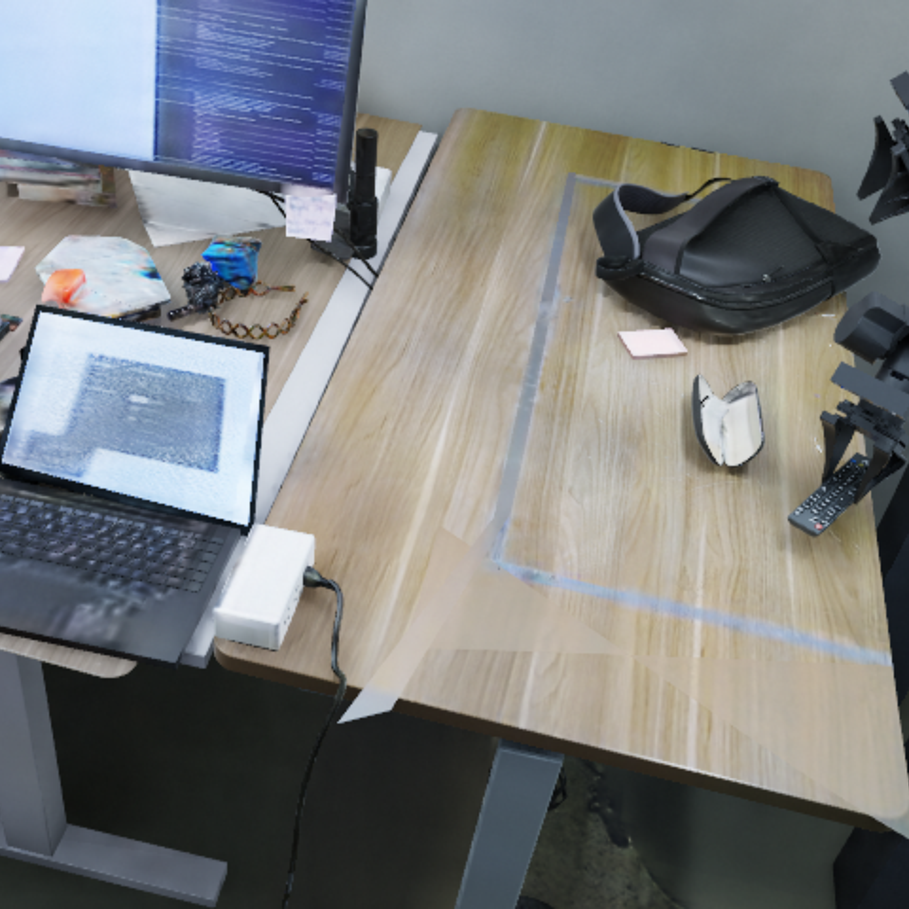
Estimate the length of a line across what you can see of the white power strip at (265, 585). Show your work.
Real span ≈ 7.8 cm
Edge pixels: (231, 572), (298, 599)
Apparent span = √((298 - 231)² + (599 - 572)²) = 72 px
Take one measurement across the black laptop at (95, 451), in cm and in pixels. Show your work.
Real span ≈ 39.4 cm
Edge pixels: (55, 643), (124, 320)
Apparent span = √((124 - 55)² + (643 - 320)²) = 330 px
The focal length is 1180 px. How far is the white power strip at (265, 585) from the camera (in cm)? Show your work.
Depth = focal length · real span / apparent span = 1180 · 7.8 / 72 = 127.8 cm
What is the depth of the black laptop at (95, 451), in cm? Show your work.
Depth = focal length · real span / apparent span = 1180 · 39.4 / 330 = 140.9 cm
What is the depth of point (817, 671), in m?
1.308
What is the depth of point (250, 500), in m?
1.450
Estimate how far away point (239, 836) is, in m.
2.047
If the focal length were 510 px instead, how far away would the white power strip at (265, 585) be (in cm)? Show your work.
Depth = focal length · real span / apparent span = 510 · 7.8 / 72 = 55.2 cm
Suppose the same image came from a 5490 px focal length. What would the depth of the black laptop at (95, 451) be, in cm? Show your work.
Depth = focal length · real span / apparent span = 5490 · 39.4 / 330 = 655.5 cm
